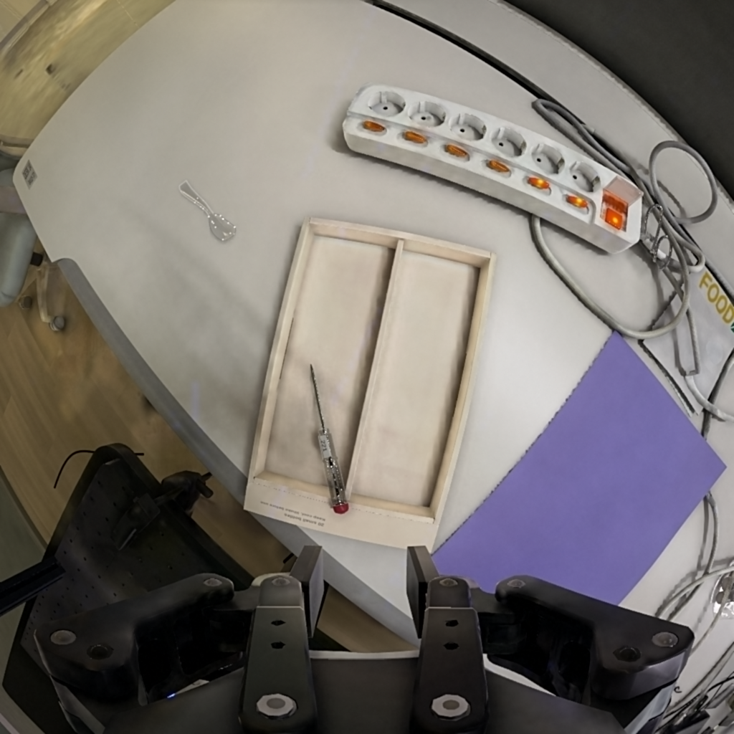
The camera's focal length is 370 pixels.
The distance between the lens and the point at (334, 47) is 0.362 m.
The screwdriver at (330, 462) has a depth from the camera of 0.320 m.
The nearer to the camera, of the white power strip at (469, 157) and the clear plastic spoon at (227, 229), is the white power strip.
The camera's distance to the point at (67, 558) is greater than its distance to the point at (595, 666) by 0.289 m.
